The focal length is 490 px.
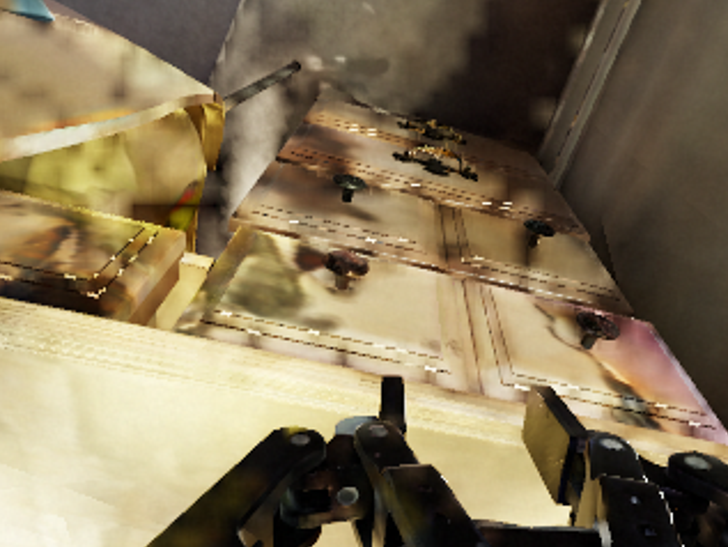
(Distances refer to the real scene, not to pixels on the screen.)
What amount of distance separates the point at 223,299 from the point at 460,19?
73.3 cm

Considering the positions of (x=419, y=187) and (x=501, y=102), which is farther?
(x=501, y=102)

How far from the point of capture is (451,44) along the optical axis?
2.863ft

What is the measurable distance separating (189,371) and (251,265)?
0.381 feet

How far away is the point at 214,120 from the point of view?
21.49 inches

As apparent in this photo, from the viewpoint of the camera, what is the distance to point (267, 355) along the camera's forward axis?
25.0 cm

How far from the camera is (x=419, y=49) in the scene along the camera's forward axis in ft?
2.887

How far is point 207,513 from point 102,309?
0.221m

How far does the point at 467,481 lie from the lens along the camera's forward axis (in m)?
0.263

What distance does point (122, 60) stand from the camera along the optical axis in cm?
39.9

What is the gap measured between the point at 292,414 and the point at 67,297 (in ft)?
0.452

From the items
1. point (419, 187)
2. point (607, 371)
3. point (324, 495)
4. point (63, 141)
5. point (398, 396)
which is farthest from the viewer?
point (419, 187)

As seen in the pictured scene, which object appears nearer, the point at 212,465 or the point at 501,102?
the point at 212,465

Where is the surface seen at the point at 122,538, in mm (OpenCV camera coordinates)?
(-158, 176, 312)

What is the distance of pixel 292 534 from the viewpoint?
11.0 centimetres

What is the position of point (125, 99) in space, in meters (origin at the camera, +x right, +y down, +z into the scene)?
(-0.144, -0.101, 0.331)

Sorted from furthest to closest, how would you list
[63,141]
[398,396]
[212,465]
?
[212,465], [63,141], [398,396]

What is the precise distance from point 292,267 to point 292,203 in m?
0.108

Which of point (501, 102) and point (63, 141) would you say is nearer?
point (63, 141)

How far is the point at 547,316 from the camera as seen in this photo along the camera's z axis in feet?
1.214

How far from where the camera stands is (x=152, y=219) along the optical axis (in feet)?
1.691

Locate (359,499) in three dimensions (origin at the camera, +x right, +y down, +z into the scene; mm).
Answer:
(-1, 55, 112)

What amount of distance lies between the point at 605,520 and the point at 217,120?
1.765 ft
